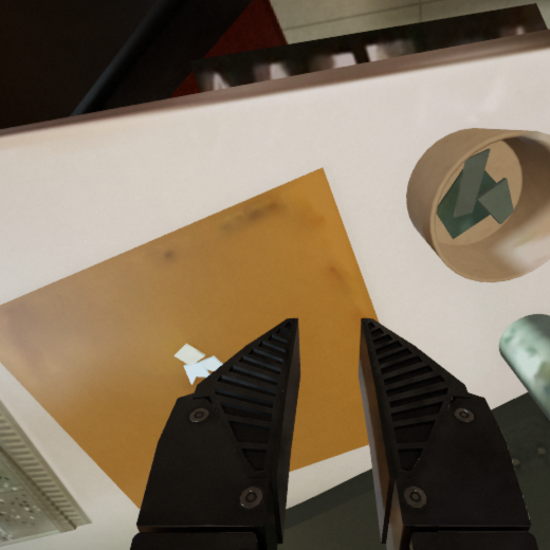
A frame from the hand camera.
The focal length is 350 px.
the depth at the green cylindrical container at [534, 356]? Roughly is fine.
16 centimetres.
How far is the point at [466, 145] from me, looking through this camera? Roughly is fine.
Looks like 12 centimetres.
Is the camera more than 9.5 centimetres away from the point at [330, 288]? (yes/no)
Yes
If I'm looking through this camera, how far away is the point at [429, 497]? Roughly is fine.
The camera is 6 centimetres from the point at [429, 497].
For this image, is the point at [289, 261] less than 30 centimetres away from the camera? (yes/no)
Yes
